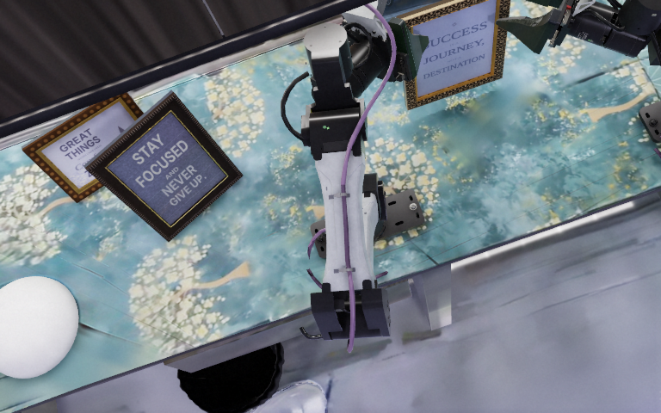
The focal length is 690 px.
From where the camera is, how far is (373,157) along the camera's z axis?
1.285 metres

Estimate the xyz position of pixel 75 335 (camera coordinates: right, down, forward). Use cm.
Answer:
(-47.1, 23.9, 126.5)

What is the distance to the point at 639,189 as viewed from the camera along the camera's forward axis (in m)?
1.182

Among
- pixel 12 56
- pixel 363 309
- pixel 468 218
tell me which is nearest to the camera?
pixel 12 56

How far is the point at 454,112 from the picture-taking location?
128.8 cm

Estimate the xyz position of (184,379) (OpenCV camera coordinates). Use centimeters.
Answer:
(-38.5, 45.8, 180.8)

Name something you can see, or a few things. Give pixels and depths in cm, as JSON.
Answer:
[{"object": "drawer", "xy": [278, 329], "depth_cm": 125.9}]

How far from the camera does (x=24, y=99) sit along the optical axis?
2.376 feet

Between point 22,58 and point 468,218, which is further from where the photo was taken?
point 468,218

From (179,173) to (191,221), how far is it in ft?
0.367

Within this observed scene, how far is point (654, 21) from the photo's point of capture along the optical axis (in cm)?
92.7

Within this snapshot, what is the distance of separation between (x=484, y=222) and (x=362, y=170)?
0.393 m

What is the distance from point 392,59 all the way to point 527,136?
1.588 feet

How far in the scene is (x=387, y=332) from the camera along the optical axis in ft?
2.982

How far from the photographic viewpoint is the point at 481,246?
3.923 feet

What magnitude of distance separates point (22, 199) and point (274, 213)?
526mm

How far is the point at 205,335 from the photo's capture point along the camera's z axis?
122.6 centimetres
